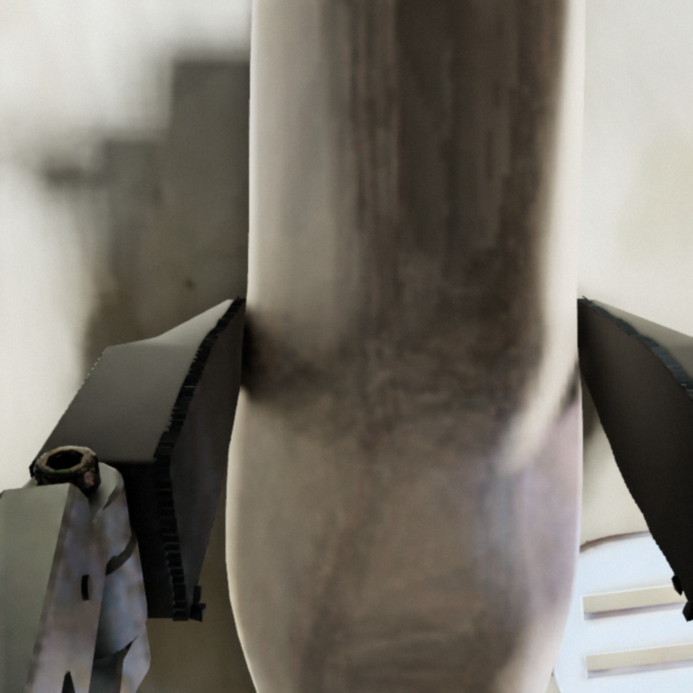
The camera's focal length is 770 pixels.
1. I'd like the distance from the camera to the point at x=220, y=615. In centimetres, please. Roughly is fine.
~17 centimetres
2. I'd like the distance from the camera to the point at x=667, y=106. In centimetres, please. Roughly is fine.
~15 centimetres
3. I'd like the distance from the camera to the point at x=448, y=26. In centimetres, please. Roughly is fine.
~7 centimetres
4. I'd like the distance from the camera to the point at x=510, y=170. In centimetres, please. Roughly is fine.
~7 centimetres
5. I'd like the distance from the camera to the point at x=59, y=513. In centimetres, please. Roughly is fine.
~5 centimetres
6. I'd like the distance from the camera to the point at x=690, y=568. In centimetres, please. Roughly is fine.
~8 centimetres
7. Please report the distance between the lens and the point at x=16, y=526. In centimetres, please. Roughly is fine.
~5 centimetres
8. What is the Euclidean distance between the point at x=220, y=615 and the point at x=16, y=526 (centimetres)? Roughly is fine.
~13 centimetres
